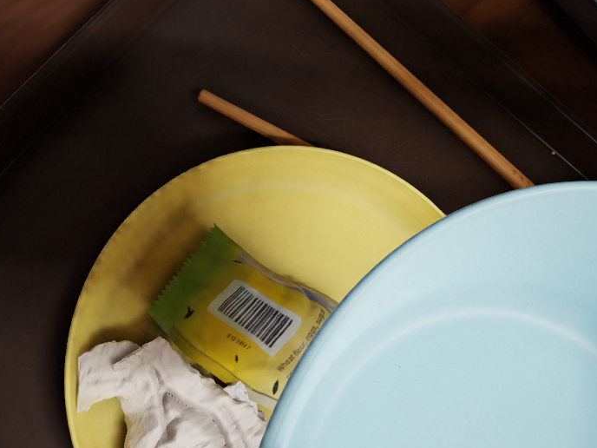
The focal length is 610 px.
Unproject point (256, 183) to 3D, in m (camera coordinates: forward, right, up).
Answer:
(0.278, -0.019, 0.018)

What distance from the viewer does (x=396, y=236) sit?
0.955 feet

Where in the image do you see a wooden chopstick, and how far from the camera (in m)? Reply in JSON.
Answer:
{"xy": [252, 124], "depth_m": 0.282}

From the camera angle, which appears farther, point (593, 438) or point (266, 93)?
point (266, 93)

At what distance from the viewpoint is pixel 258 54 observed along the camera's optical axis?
0.971ft

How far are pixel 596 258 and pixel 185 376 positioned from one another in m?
0.167

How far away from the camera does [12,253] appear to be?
253mm

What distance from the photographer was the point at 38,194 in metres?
0.259

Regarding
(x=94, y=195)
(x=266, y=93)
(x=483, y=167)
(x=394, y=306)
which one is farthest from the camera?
(x=483, y=167)

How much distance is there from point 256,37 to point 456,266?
0.694ft

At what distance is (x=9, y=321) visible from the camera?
24.7cm

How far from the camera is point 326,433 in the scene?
4.90 inches

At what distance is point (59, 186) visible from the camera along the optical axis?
262 millimetres

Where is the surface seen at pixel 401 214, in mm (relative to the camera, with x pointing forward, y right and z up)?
(289, 48, 4)

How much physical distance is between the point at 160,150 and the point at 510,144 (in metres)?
0.178

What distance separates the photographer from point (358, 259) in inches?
11.22

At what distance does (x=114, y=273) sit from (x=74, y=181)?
0.151 ft

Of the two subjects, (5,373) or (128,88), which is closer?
(5,373)
